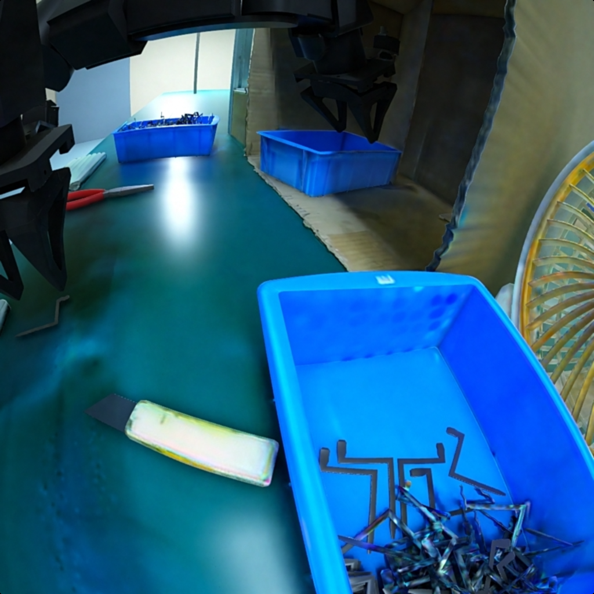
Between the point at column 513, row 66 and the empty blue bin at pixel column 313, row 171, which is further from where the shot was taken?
empty blue bin at pixel column 313, row 171
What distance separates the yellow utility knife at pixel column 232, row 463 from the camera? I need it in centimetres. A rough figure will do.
12
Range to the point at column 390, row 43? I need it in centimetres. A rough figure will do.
24
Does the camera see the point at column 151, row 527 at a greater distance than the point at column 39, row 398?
No.
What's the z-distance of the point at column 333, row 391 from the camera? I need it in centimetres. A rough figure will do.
15
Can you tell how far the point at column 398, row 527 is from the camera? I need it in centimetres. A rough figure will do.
10
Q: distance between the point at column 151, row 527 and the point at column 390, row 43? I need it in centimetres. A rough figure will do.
47
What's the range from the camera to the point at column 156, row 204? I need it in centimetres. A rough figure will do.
31
